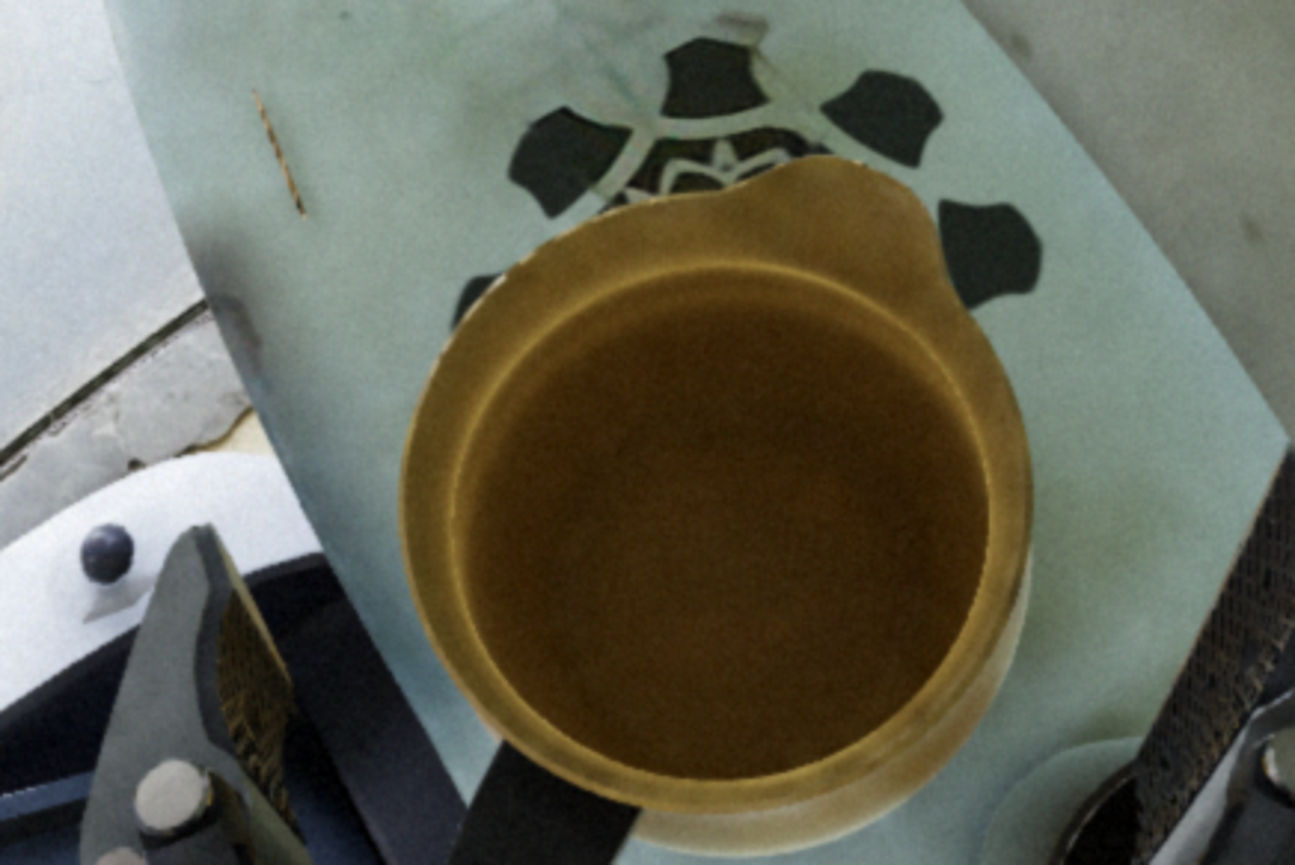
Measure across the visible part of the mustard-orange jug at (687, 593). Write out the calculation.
Actual span ≈ 9.1 cm
Edges: (416, 612), (1029, 570)
Span in the image = √((1029 - 416)² + (612 - 570)²) = 614 px
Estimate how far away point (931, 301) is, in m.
0.159
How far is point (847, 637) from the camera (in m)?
0.267
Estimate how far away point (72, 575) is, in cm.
66.4
